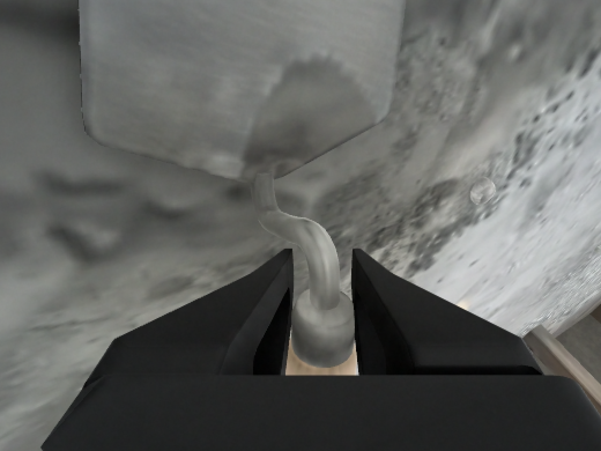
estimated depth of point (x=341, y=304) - 120mm.
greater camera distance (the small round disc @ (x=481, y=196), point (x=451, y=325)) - The small round disc @ (x=481, y=196).
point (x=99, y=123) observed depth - 114mm.
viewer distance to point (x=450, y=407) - 47mm.
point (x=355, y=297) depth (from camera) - 119mm.
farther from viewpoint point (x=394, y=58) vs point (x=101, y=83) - Point (x=394, y=58).
